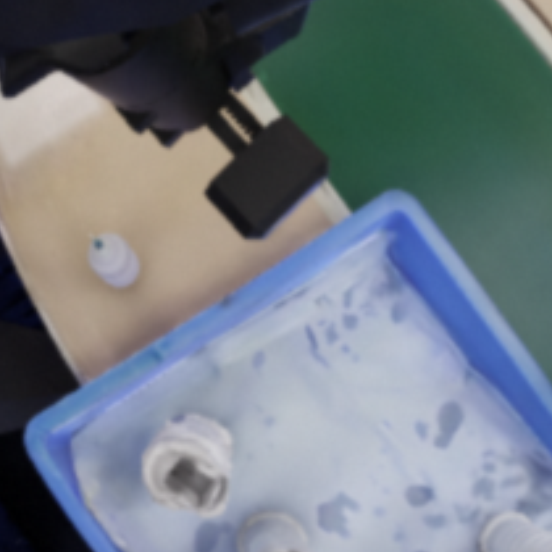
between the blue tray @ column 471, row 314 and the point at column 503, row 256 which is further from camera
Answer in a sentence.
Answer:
Out of the blue tray @ column 471, row 314 and the point at column 503, row 256, the one further from the camera is the point at column 503, row 256.
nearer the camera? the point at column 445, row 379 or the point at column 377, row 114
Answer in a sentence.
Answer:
Out of the point at column 445, row 379 and the point at column 377, row 114, closest to the camera is the point at column 445, row 379.
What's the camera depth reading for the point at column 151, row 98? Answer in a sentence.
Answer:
The depth of the point at column 151, row 98 is 21.1 centimetres.
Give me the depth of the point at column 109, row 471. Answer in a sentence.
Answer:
Seen from the camera, the point at column 109, row 471 lies at a depth of 45.7 centimetres.
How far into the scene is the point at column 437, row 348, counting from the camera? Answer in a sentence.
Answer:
Measured from the camera, the point at column 437, row 348 is 51.9 centimetres away.
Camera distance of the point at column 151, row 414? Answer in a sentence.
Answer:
The estimated depth of the point at column 151, row 414 from the camera is 49.0 centimetres.
